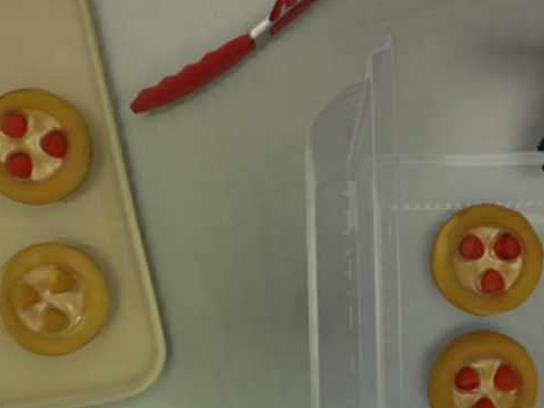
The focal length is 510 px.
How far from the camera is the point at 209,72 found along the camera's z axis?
33.9 cm

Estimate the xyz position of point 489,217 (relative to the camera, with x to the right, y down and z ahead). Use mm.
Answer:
(141, 11, 319)

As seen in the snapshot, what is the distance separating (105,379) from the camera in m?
0.342

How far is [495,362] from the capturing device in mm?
310

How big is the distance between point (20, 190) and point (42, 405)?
0.466 ft

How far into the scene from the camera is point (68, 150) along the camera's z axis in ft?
1.099

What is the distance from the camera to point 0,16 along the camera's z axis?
372 mm

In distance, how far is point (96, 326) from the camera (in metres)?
0.322

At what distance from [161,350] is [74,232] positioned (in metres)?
0.100

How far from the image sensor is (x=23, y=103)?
337 millimetres

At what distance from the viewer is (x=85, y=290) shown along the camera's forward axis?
324 millimetres

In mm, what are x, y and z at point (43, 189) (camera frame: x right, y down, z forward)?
(-142, -6, 330)

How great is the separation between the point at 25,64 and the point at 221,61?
0.452 ft
